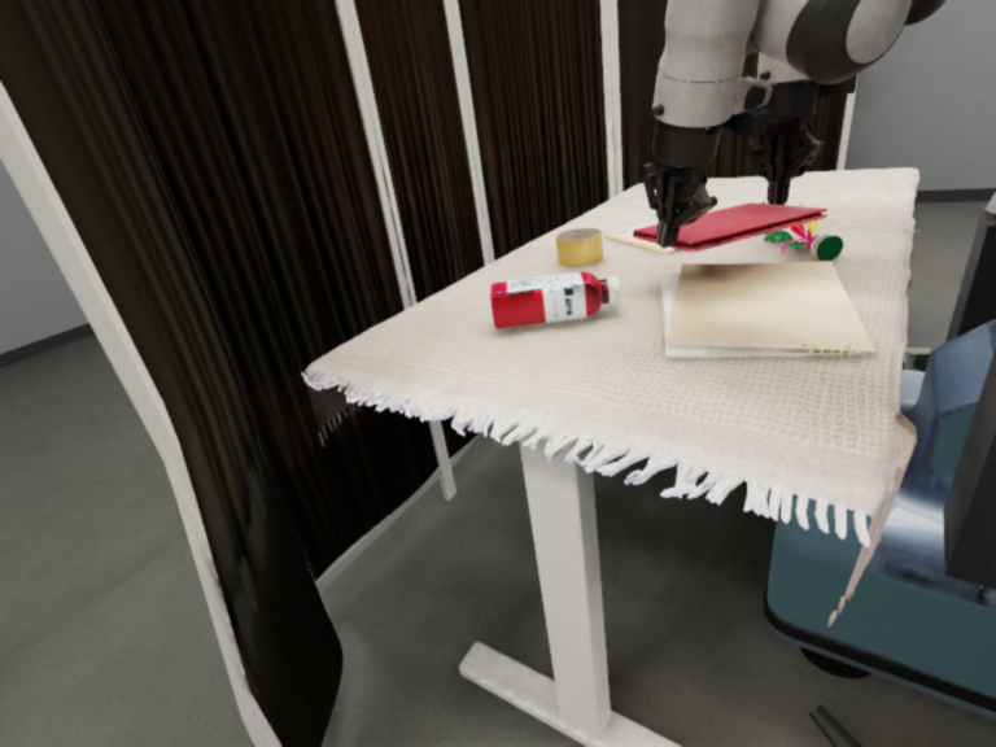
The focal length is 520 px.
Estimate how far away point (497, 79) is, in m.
1.49
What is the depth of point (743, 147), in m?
2.04
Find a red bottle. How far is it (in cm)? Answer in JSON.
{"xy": [555, 298], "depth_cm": 74.8}
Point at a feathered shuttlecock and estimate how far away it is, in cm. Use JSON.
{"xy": [824, 244], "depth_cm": 82.3}
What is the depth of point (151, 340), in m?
0.56
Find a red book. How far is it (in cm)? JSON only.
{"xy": [735, 226], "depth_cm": 73.2}
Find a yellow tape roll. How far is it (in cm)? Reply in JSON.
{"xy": [568, 252], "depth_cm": 98.8}
